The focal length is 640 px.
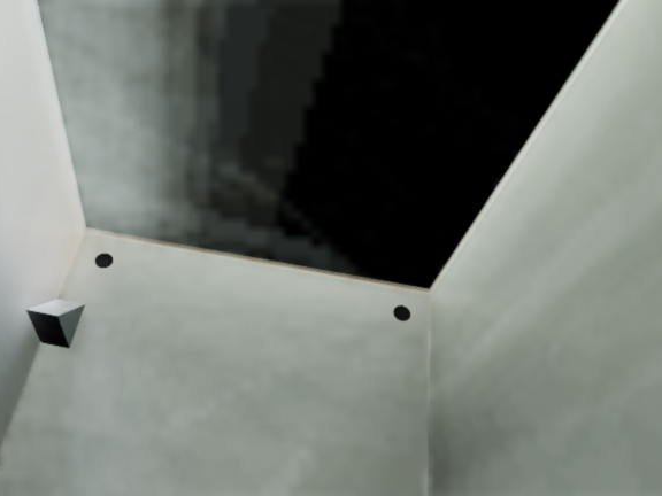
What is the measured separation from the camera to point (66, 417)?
3.499 ft

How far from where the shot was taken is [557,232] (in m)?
0.804

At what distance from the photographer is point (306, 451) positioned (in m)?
1.109

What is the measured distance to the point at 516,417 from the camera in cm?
82.1

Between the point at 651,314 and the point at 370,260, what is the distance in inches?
27.22

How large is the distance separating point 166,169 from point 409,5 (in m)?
0.506

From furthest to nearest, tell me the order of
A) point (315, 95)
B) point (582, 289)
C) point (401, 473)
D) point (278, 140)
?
point (401, 473) > point (278, 140) > point (315, 95) > point (582, 289)

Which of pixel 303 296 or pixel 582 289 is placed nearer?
pixel 582 289

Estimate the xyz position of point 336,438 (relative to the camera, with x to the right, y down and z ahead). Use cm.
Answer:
(0.9, 33.5, 113.1)

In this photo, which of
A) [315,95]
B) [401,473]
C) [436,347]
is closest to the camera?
[315,95]

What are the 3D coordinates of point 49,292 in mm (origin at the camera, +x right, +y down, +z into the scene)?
(-501, 79, 1126)

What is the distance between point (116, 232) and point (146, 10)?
552 millimetres

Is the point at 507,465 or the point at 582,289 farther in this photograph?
the point at 507,465

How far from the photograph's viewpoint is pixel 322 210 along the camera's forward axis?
3.706ft

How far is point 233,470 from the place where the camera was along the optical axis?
1.070 m

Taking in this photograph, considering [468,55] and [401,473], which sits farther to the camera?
[401,473]

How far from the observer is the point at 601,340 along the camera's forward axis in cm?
66.0

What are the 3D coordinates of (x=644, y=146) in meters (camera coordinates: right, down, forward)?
(0.311, -0.101, 0.651)

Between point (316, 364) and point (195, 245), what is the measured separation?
1.099 ft

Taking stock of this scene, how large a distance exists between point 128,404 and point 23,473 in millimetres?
189

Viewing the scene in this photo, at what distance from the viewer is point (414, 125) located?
938mm

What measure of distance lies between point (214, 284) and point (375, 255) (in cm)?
31.9

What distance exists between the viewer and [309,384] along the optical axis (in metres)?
1.177
